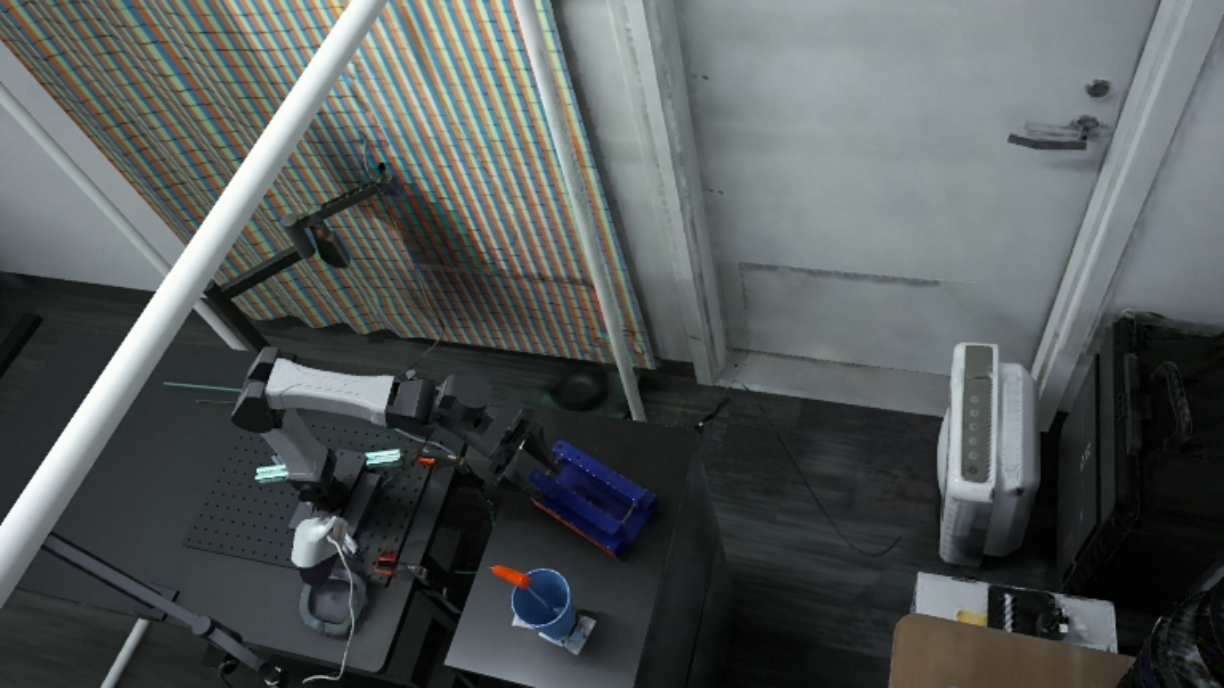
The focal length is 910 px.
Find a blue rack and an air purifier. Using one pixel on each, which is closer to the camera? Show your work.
Blue rack: pixel (569, 499), depth ≈ 153.2 cm
Air purifier: pixel (1000, 476), depth ≈ 205.1 cm
Depths: 153.2 < 205.1
Closer to the camera: blue rack
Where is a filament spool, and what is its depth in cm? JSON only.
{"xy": [1184, 664], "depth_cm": 121.4}
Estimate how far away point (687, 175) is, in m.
2.147
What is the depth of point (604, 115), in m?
2.003
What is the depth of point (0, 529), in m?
0.718
